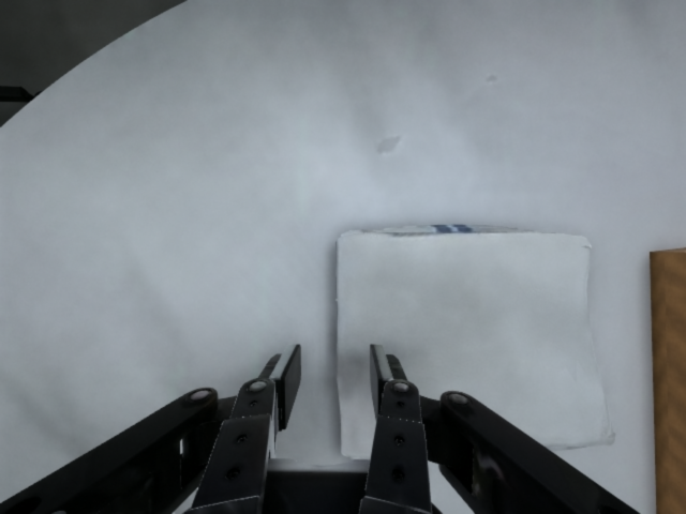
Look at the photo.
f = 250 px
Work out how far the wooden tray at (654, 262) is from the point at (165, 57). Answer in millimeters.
361 millimetres
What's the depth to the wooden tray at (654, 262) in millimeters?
190 millimetres
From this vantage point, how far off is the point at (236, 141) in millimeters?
144 millimetres
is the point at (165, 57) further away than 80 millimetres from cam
yes
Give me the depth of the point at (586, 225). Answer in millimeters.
182 millimetres
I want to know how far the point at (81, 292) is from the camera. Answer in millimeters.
135 millimetres
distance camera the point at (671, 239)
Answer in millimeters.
195 millimetres
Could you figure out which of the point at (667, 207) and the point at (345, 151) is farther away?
the point at (667, 207)
